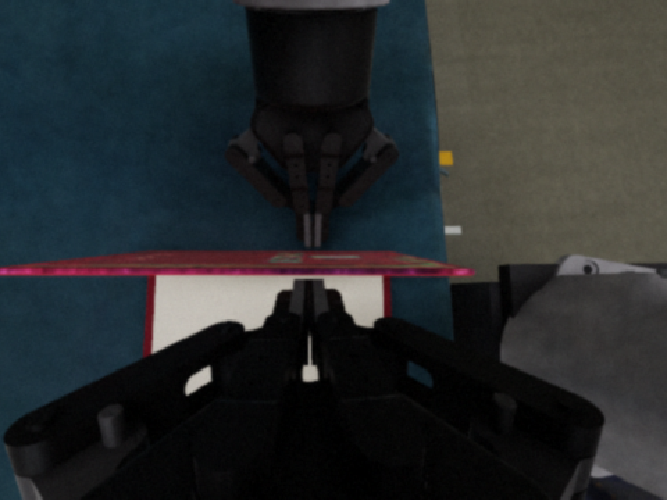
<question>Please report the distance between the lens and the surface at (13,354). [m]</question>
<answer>Approximately 0.283 metres.</answer>
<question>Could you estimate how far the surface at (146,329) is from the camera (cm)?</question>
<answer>Approximately 29.2 centimetres.</answer>
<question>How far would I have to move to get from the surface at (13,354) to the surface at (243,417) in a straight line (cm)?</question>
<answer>Approximately 35.2 centimetres.</answer>
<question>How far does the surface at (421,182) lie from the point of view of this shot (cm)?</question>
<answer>Approximately 33.3 centimetres.</answer>
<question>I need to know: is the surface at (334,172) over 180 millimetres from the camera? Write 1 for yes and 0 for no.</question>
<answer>1</answer>
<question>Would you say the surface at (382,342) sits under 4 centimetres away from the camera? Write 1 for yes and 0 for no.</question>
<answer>0</answer>
